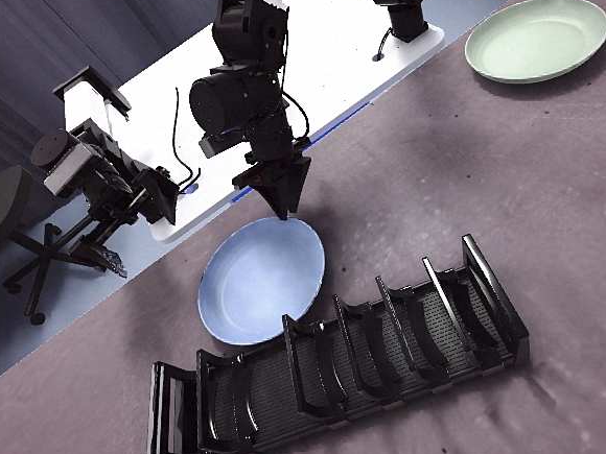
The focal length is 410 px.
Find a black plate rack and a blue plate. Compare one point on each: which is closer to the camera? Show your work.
Black plate rack: pixel (430, 350), depth ≈ 43.2 cm
Blue plate: pixel (269, 267), depth ≈ 59.5 cm
Depths: 43.2 < 59.5
Closer: black plate rack
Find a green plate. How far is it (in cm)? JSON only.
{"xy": [575, 32], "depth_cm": 62.9}
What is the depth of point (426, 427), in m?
0.41
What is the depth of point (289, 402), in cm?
46.4
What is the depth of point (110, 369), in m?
0.61
